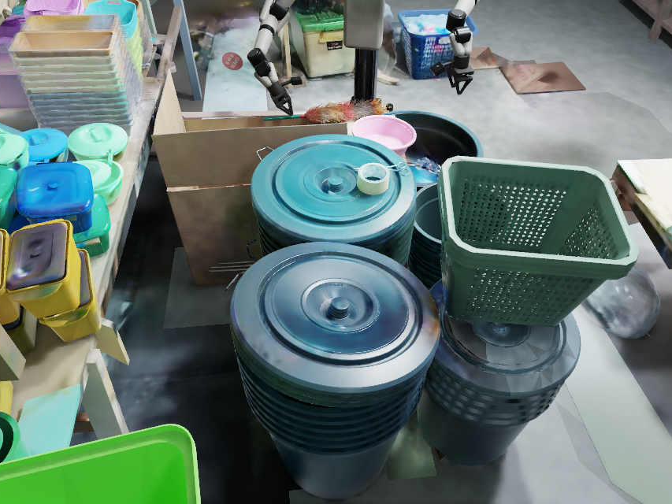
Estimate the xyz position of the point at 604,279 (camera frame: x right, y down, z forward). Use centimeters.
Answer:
(64.1, 6.7, 129.8)

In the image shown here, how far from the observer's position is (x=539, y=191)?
149.2 cm

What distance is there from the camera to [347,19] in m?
2.354

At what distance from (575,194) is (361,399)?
0.835 metres

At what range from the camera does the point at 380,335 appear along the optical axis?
1.239m

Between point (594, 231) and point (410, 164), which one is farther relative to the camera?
point (410, 164)

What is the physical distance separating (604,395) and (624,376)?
0.130 m

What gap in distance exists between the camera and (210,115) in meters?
2.319

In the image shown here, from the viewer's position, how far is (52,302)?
1.252 meters

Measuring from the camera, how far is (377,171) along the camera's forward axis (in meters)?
1.670

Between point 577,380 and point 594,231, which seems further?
point 577,380

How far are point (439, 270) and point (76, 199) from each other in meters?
1.131

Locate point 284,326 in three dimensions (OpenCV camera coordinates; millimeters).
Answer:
(-114, 166, 1221)

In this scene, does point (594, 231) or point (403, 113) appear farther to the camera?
point (403, 113)

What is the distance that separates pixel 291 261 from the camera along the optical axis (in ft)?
4.653

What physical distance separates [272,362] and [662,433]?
59.51 inches

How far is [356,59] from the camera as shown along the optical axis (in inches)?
102.33
